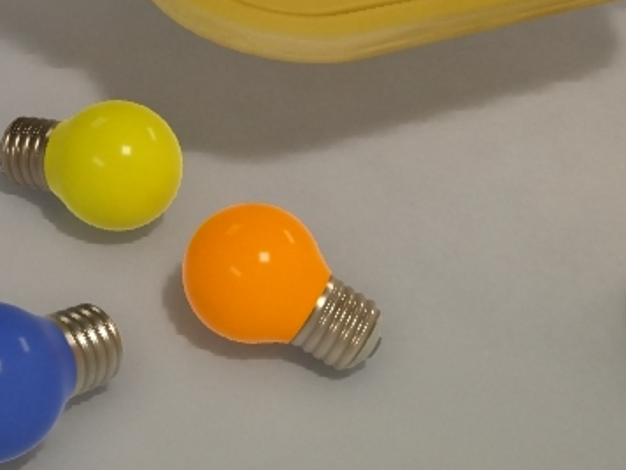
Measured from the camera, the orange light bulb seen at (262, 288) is 29.8 cm away.
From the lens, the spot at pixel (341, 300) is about 31.2 cm away.
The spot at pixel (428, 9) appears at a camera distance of 35.3 cm.
